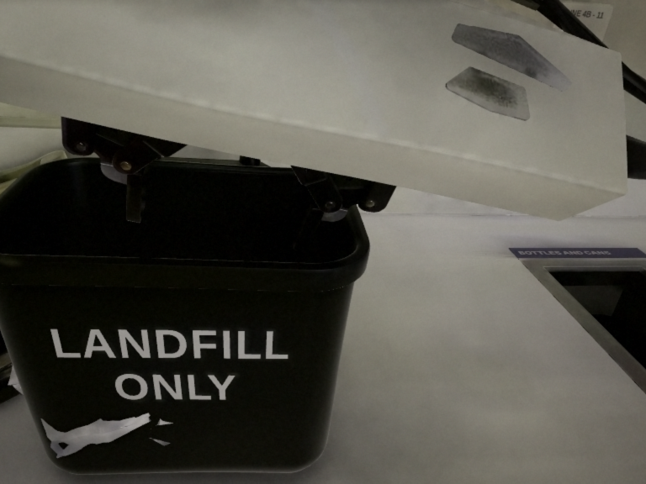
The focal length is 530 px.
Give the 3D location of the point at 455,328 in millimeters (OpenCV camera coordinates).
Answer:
(120, 78, 489)

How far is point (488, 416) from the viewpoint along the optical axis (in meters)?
0.40

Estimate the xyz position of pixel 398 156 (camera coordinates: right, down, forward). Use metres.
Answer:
(0.015, -0.017, 0.109)

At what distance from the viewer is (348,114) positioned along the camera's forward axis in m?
0.10

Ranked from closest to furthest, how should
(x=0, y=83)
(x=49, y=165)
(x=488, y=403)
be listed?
(x=0, y=83)
(x=49, y=165)
(x=488, y=403)

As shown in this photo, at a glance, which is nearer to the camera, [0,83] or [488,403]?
[0,83]

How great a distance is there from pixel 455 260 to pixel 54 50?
0.55m

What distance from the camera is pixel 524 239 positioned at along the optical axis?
663mm

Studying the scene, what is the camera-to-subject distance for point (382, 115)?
0.10 m

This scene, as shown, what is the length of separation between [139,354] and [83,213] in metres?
0.12

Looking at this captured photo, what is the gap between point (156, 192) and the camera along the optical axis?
333 mm

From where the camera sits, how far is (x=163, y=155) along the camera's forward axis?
0.724ft

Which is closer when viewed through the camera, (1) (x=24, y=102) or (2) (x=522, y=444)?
(1) (x=24, y=102)

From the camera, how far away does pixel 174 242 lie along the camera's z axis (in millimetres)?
350

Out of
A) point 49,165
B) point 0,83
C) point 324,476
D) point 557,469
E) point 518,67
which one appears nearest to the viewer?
point 0,83

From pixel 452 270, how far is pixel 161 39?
51.7 cm

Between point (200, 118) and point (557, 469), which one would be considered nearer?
point (200, 118)

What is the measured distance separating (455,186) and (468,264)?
49.3 centimetres

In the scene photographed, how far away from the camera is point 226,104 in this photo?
0.318 ft

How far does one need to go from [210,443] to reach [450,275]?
0.35 metres

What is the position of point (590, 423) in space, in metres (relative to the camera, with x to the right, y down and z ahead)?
(0.198, 0.135, 0.402)

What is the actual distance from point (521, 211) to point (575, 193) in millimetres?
15

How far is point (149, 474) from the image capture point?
1.063 ft
